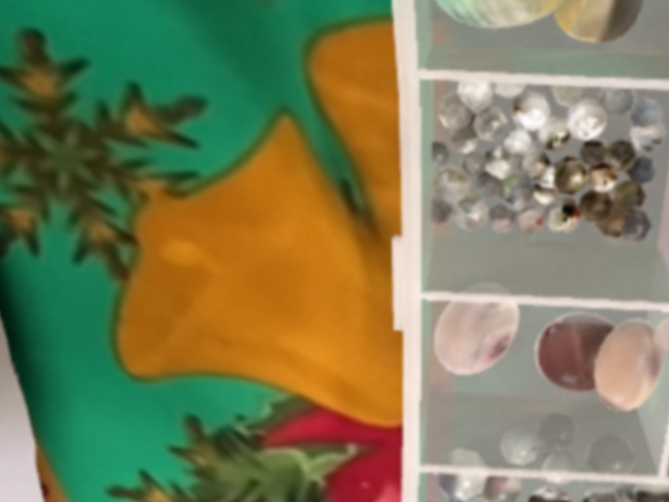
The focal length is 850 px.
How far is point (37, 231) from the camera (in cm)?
16.0
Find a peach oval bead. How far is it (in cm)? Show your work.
Position in the image: (625, 375)
Endpoints: (612, 409), (644, 321)
Apparent span = sqrt((644 - 612)**2 + (409 - 321)**2) = 94 px
True span ~ 1.7 cm
Depth = focal length * true span / apparent span = 850 * 1.7 / 94 = 15.4 cm
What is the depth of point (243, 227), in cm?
15.8
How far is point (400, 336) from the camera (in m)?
0.168
